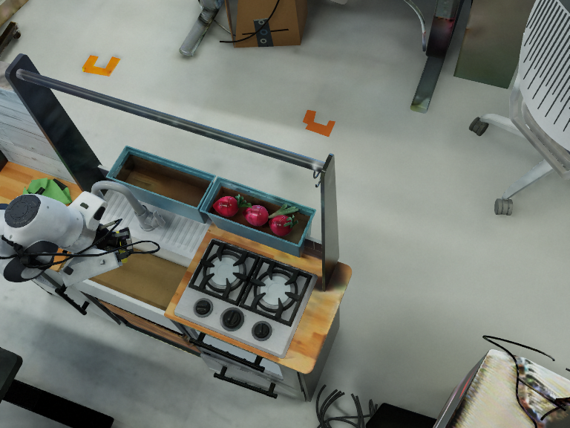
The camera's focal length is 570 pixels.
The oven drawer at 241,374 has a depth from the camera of 1.79 m.
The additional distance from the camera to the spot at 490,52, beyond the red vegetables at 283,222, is 0.88 m.
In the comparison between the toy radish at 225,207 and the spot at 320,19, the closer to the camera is the toy radish at 225,207.
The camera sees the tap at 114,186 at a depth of 1.37 m.
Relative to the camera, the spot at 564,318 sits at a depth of 1.91 m.
